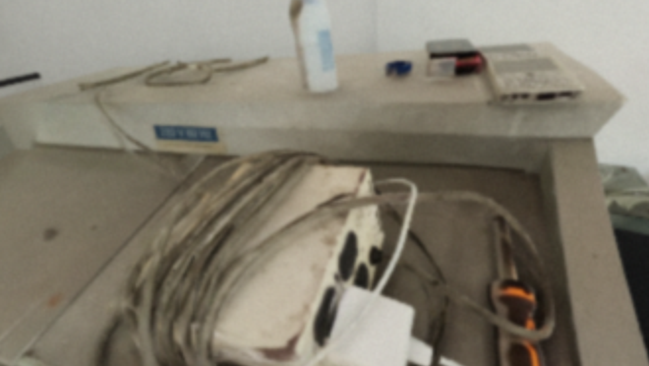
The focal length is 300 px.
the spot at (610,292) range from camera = 0.205 meters
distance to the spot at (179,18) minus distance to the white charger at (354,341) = 0.693 meters
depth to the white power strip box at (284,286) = 0.179 meters
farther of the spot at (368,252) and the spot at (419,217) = the spot at (419,217)
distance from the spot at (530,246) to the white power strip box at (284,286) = 0.207 meters
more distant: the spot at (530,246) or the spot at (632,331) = the spot at (530,246)
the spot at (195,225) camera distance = 0.217 meters
